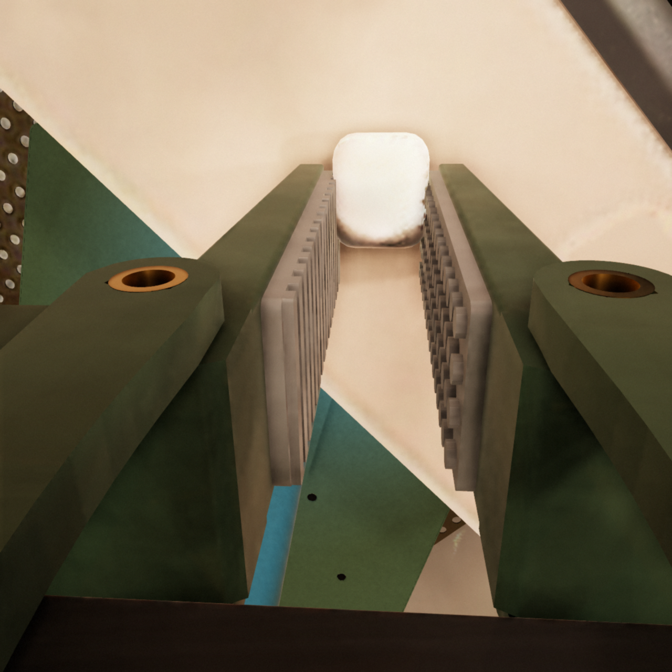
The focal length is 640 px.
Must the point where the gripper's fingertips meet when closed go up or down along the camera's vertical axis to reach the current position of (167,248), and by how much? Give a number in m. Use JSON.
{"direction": "up", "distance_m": 0.071}

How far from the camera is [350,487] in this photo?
2.571ft

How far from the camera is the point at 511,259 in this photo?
6.8 cm

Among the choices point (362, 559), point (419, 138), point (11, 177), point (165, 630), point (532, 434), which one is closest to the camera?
point (165, 630)

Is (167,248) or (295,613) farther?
(167,248)

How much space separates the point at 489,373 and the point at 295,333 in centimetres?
1.9

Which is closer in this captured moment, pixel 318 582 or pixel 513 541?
pixel 513 541

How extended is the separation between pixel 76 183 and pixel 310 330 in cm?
64.5

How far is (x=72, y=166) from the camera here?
641 millimetres

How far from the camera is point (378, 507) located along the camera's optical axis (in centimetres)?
79.4

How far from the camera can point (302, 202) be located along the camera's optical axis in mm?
93

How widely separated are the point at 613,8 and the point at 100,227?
628 mm

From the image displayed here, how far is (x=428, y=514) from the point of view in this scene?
792 mm

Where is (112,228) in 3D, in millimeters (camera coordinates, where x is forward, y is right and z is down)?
(665, -231, -111)

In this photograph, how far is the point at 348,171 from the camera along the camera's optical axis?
111mm

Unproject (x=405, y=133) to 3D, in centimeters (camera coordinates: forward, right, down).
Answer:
(11.4, 1.2, -3.6)

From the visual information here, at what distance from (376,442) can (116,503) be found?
71.3 cm

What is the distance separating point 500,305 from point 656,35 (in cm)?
8.7

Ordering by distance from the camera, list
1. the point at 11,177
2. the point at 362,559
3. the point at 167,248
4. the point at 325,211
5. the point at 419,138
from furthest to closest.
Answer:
the point at 11,177 → the point at 362,559 → the point at 167,248 → the point at 419,138 → the point at 325,211

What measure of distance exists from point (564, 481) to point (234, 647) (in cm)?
3.2

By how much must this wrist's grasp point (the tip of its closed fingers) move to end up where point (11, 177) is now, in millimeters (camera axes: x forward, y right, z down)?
(855, -501, -221)

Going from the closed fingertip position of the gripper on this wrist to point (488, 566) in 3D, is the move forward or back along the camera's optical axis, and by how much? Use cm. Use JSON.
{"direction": "back", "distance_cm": 6.4}

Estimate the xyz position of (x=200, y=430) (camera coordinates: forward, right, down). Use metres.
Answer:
(0.049, -0.010, 0.007)

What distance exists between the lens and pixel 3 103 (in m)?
0.93

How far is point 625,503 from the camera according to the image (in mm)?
49

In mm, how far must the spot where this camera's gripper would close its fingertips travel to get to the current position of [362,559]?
773

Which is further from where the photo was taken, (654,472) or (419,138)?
(419,138)
